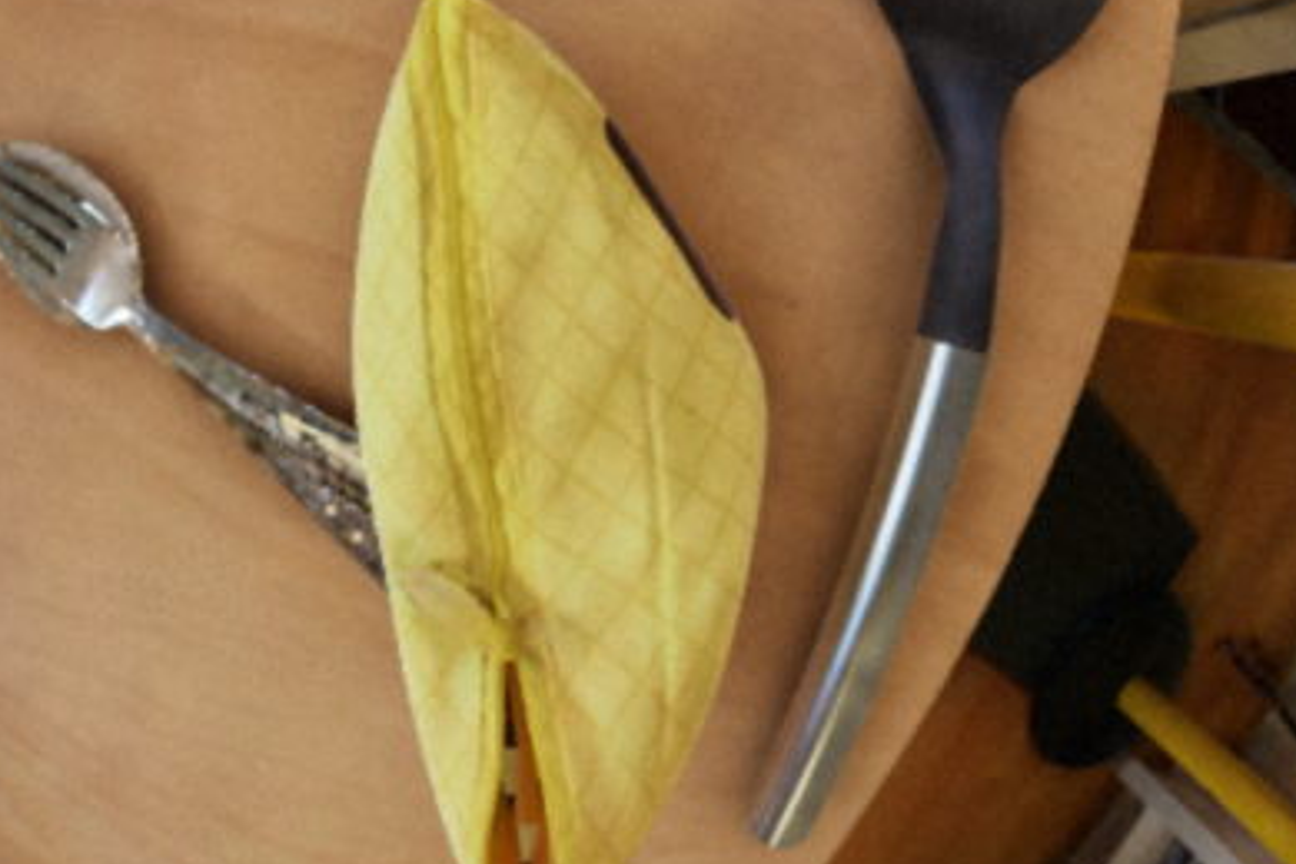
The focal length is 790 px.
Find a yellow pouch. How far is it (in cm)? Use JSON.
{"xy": [530, 314], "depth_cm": 14.4}
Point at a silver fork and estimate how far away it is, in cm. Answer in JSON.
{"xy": [98, 257], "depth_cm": 18.8}
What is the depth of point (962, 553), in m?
0.205
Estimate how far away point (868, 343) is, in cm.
19.7
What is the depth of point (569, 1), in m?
0.186
